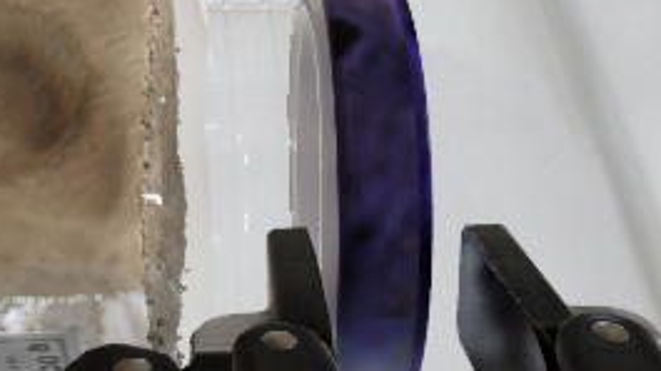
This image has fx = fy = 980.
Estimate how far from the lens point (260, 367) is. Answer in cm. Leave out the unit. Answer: 11.6
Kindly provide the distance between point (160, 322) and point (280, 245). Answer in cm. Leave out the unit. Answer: 3.6
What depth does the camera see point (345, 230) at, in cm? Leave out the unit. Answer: 16.9
